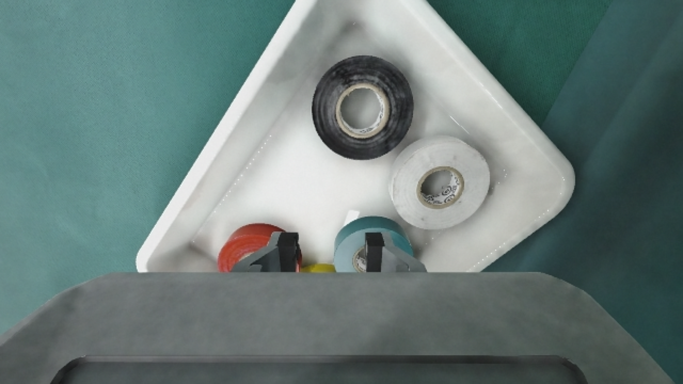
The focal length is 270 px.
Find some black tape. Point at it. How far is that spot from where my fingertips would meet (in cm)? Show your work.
Where the fingertips would meet: pixel (331, 240), depth: about 16.5 cm
Black tape: pixel (399, 105), depth: about 18.6 cm
Ahead = object depth - fingertip depth = 18.6 - 16.5 = 2.1 cm
Right of the fingertips: about 4.6 cm
Down from the fingertips: about -9.0 cm
Straight-line distance = sqrt(ahead^2 + right^2 + down^2) = sqrt(2.1^2 + 4.6^2 + (-9.0)^2) = 10.3 cm
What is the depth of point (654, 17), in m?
0.160
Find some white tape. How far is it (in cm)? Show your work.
Location: (467, 198)
Edge pixels: (388, 182), (489, 182)
Apparent size = 489 - 388 = 101 px
True size: about 7.8 cm
Depth = focal length * true size / apparent size = 270 * 7.8 / 101 = 20.9 cm
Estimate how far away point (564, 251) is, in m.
0.202
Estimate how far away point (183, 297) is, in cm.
9.8
